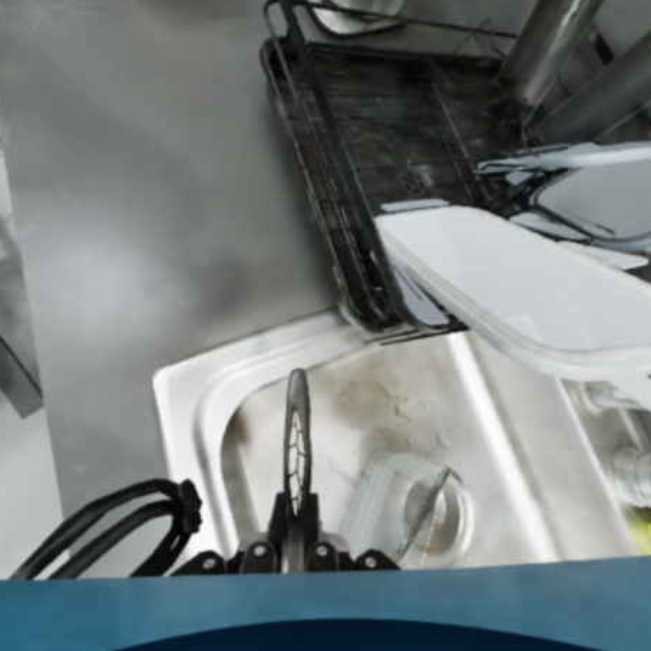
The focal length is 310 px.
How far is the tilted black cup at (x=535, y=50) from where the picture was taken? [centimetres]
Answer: ~27.8 centimetres.
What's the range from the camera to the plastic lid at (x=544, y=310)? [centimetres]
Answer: ~14.8 centimetres.
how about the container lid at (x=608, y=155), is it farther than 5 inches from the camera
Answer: Yes.
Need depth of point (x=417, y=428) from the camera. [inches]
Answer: ~17.7 inches.
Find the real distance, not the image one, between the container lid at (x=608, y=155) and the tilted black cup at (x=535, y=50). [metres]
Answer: ~0.185 metres.
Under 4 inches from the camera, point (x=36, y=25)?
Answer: No.
